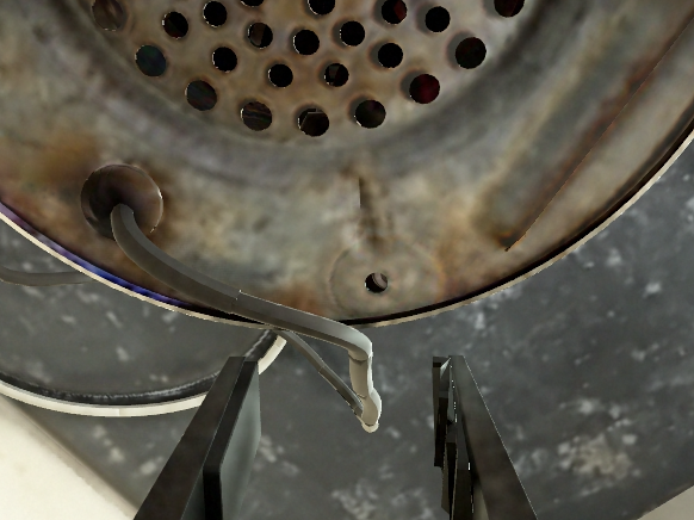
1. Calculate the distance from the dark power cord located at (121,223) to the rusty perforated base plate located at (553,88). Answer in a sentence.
A string stretched from the dark power cord located at (121,223) to the rusty perforated base plate located at (553,88) would measure 8.9 cm.
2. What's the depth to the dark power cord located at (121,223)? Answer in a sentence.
The distance from the camera to the dark power cord located at (121,223) comes out to 15.3 cm.
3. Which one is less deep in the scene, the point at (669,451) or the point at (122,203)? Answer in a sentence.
Looking at the point at (669,451) and the point at (122,203), the camera sits closer to the point at (122,203).
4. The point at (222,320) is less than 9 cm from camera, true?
No.
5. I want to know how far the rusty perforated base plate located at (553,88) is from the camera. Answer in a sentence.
The distance from the camera to the rusty perforated base plate located at (553,88) comes out to 14.9 cm.
